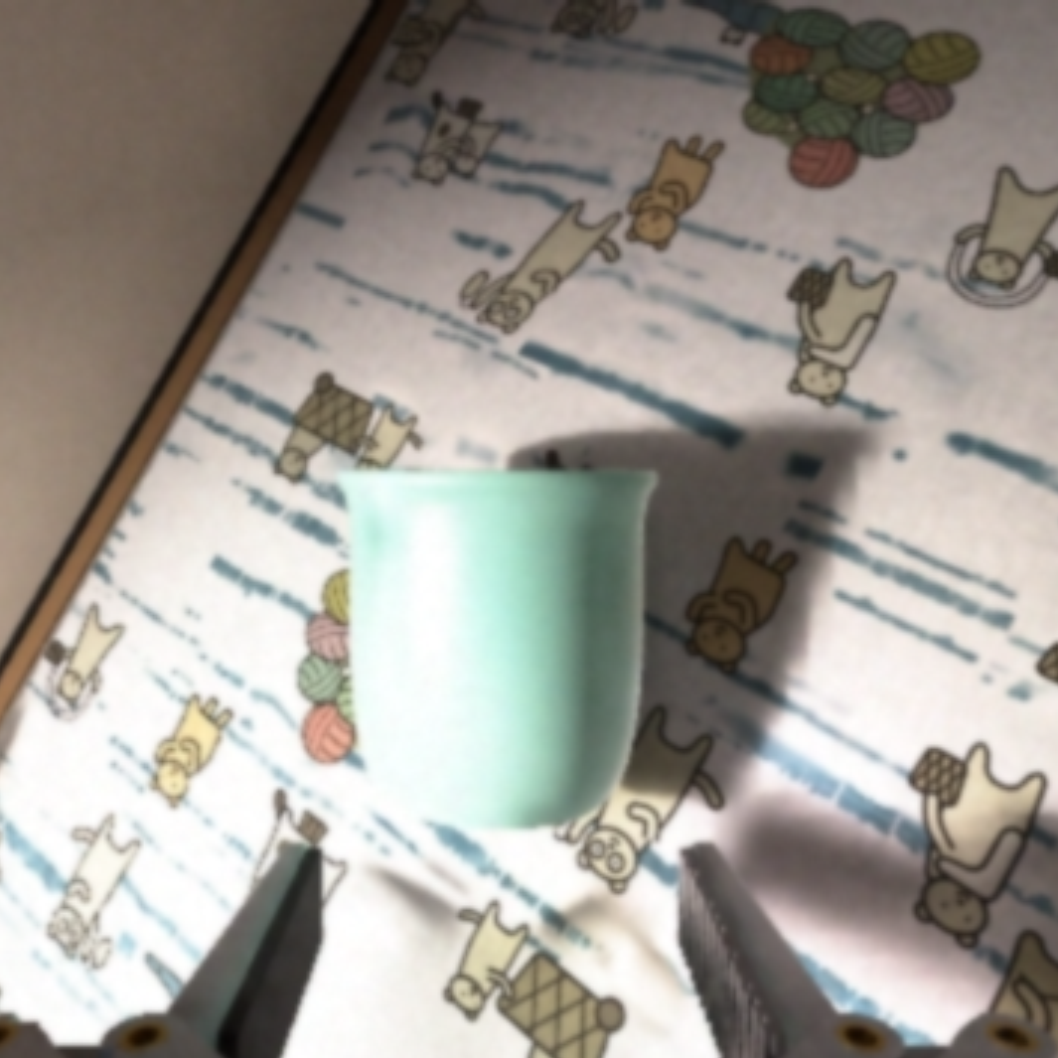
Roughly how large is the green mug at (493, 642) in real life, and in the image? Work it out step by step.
Real size ≈ 8.8 cm
Edges: (491, 830), (496, 470)
Size in the image = √((496 − 491)² + (830 − 470)²) = 360 px
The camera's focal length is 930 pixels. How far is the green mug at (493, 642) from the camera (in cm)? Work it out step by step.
Depth = focal length × real size / size in the image = 930 × 8.8 / 360 = 22.7 cm
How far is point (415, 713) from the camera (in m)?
0.226
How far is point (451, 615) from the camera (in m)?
0.220
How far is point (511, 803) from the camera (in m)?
0.225
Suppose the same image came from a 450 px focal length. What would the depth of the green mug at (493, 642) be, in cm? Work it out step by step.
Depth = focal length × real size / size in the image = 450 × 8.8 / 360 = 11.0 cm
